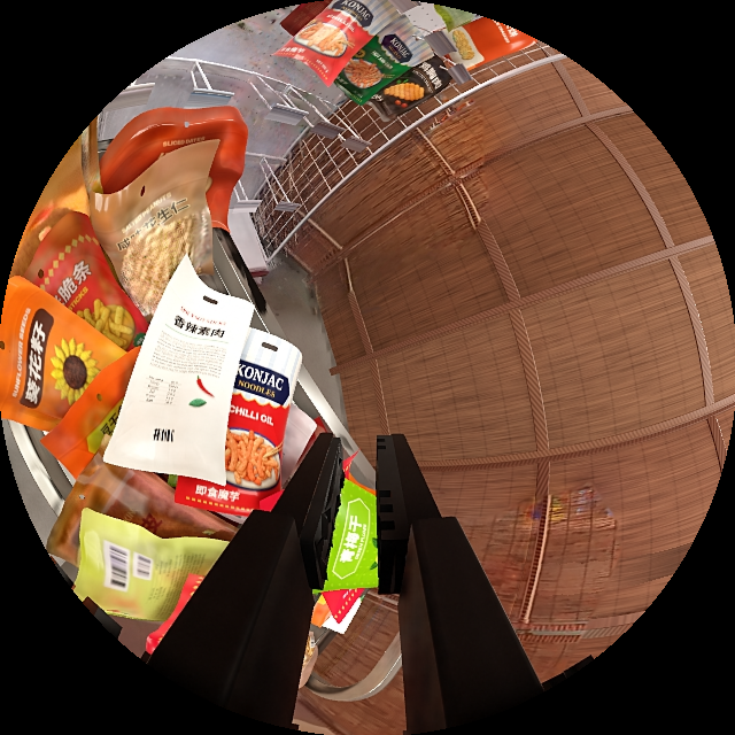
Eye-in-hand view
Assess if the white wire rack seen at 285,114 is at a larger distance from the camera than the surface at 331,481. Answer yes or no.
yes
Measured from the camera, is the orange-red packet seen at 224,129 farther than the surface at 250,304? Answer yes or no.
no
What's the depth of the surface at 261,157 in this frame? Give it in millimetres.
641
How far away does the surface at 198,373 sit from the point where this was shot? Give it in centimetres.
22.6
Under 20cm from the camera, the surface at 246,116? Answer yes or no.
no
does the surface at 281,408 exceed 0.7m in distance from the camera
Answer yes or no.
no
